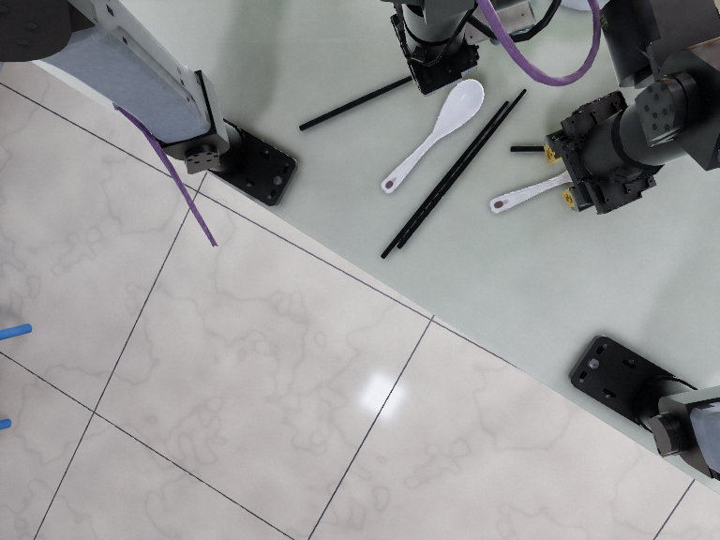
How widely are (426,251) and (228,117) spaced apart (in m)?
0.32

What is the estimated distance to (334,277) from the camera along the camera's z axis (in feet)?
4.17

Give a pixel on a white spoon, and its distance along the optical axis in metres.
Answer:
[473,92], 0.511 metres

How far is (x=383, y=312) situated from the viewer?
1255 mm

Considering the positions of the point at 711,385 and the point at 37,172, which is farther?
the point at 37,172

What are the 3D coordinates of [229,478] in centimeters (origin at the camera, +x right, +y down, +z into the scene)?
(-40.7, 65.0, 135.4)

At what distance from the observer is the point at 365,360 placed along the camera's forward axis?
1.27 metres

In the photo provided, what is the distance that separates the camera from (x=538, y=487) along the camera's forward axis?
1.21 m

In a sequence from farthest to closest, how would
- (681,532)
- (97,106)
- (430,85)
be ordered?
(97,106), (681,532), (430,85)

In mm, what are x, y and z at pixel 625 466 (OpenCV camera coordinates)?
(718, 530, 1174)

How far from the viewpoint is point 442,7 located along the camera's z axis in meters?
0.30

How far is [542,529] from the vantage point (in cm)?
121.5

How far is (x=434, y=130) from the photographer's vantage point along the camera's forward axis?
1.747 ft

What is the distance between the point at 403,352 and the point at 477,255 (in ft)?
2.49

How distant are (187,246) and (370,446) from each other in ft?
2.69

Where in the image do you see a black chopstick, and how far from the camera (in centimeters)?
[305, 126], 56.1 centimeters

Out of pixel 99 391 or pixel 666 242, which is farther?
pixel 99 391

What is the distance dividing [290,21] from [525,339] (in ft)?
1.66

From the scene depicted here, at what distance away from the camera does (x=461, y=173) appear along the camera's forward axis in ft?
1.76
